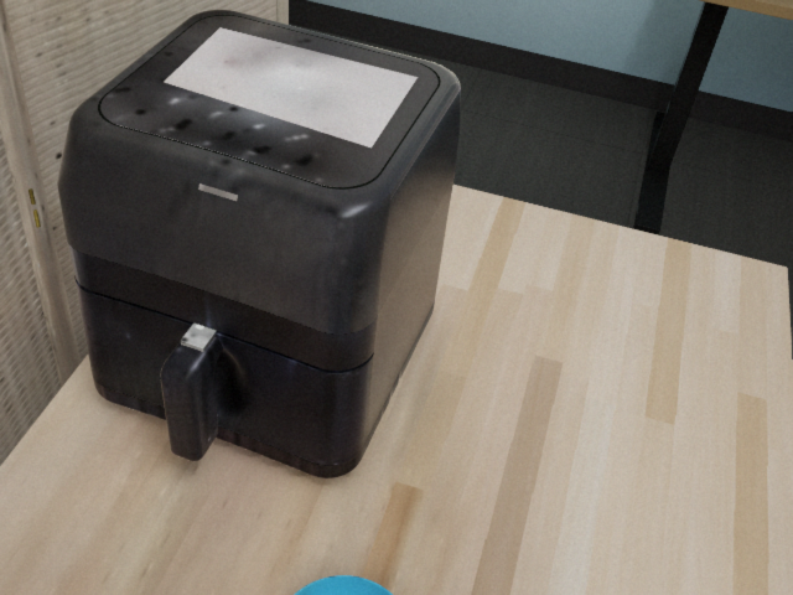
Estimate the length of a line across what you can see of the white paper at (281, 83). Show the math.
Actual size ≈ 20.0 cm
Opposite edges: (186, 59), (395, 112)
Size in the image = √((395 − 186)² + (112 − 59)²) = 216 px
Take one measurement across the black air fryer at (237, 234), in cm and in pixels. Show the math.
Actual size ≈ 38.2 cm
Opposite edges: (58, 188), (437, 285)
Size in the image = √((437 − 58)² + (285 − 188)²) = 391 px
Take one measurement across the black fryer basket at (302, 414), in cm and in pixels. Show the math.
Actual size ≈ 28.2 cm
Opposite edges: (89, 357), (366, 430)
Size in the image = √((366 − 89)² + (430 − 357)²) = 286 px
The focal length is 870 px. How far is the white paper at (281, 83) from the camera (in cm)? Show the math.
Depth = focal length × actual size / size in the image = 870 × 20.0 / 216 = 80.6 cm
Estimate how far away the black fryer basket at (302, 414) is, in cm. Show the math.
Depth = focal length × actual size / size in the image = 870 × 28.2 / 286 = 85.8 cm
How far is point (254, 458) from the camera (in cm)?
86.4
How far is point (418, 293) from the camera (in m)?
0.883
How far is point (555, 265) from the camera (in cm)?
111.7
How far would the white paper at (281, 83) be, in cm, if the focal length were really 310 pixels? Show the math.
Depth = focal length × actual size / size in the image = 310 × 20.0 / 216 = 28.7 cm
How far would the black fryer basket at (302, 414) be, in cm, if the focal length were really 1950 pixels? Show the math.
Depth = focal length × actual size / size in the image = 1950 × 28.2 / 286 = 192.3 cm
